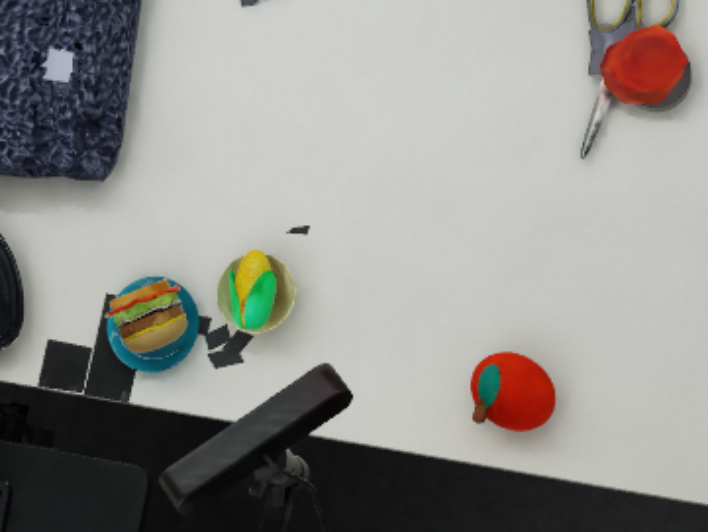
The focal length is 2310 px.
what is distance of the scissors @ <614, 34> to the camera -> 2.31 m
Tell me if the red toy fruit @ <497, 385> is beyond 3.9 m from the camera. -> no
The scissors @ <614, 34> from the toy burger @ <140, 315>, distance? -> 0.55 m
What's the as-the-crow-flies distance from the spot at pixel <140, 32> to the red toy fruit @ <497, 385>? -> 0.55 m
depth from camera for the toy burger @ <140, 315> -> 2.30 m
